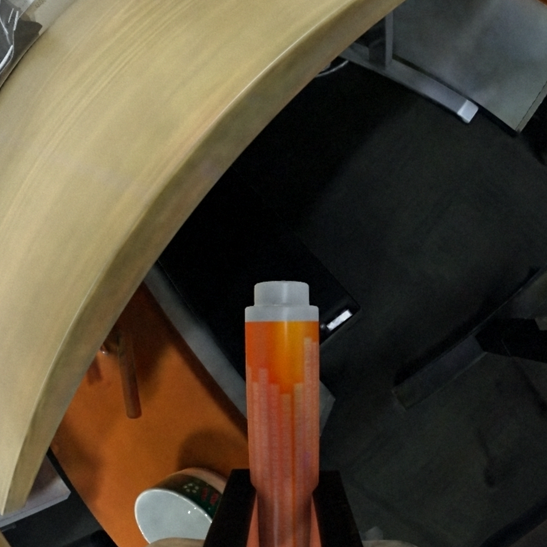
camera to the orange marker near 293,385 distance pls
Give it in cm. Roughly 5.8 cm from the viewpoint.
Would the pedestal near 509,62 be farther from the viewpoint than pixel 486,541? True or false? True
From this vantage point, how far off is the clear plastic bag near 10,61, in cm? 20.7 cm.
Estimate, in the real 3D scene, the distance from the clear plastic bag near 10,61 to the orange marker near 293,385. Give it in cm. It's about 42.9 cm.
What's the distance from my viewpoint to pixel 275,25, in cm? 11.2 cm or so.
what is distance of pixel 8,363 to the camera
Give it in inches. It's roughly 5.2 in from the lens.
